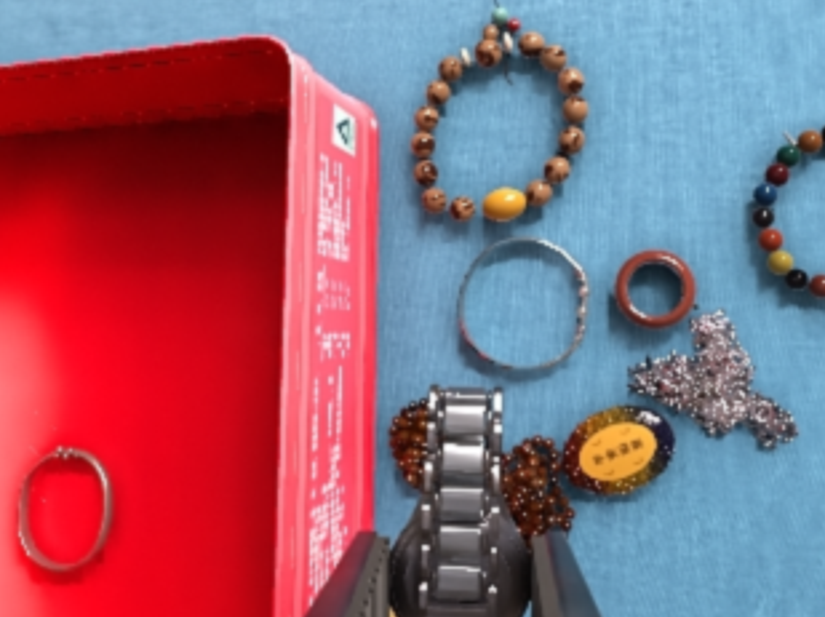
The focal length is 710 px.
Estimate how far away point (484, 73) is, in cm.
28.9
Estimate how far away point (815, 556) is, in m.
0.237
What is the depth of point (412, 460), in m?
0.267
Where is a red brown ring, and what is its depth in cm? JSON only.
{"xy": [623, 295], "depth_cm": 25.5}
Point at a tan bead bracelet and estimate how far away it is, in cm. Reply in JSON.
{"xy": [535, 46], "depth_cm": 27.6}
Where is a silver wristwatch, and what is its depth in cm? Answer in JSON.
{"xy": [476, 543], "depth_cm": 14.4}
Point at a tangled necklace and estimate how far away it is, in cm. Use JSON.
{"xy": [687, 380], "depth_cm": 25.1}
